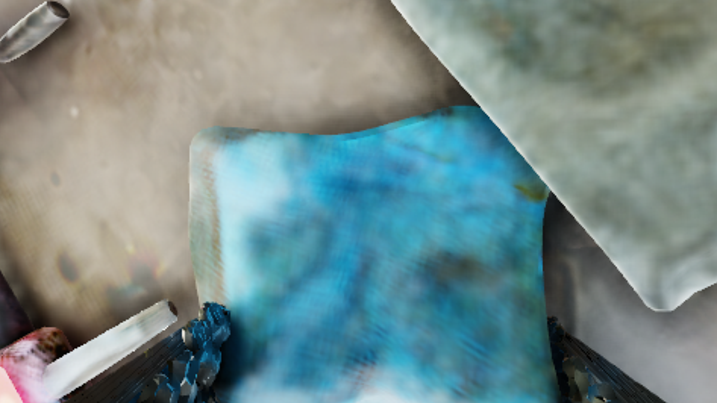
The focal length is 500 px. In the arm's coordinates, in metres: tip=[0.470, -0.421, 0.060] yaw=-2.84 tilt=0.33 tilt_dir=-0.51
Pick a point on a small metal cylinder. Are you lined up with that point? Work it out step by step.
Small metal cylinder: at (35, 28)
Where the gripper would land: (396, 306)
Offset right in the picture ≈ -0.089 m
Offset up in the picture ≈ 0.058 m
Picture right, in the arm's axes = (cos(yaw), sin(yaw)) = (cos(-2.84), sin(-2.84)) = (-0.955, -0.297)
Picture up, in the arm's axes = (-sin(yaw), cos(yaw)) = (0.297, -0.955)
Move = offset right × picture right + offset up × picture up = -0.089 × (-0.955, -0.297) + 0.058 × (0.297, -0.955) = (0.102, -0.029) m
Goal = tip + move = (0.470, -0.421) + (0.102, -0.029) = (0.572, -0.450) m
Length of the move = √(0.102² + (-0.029)²) = 0.106 m
Lined up (within 0.02 m)? 0.106 ≥ 0.02, so no
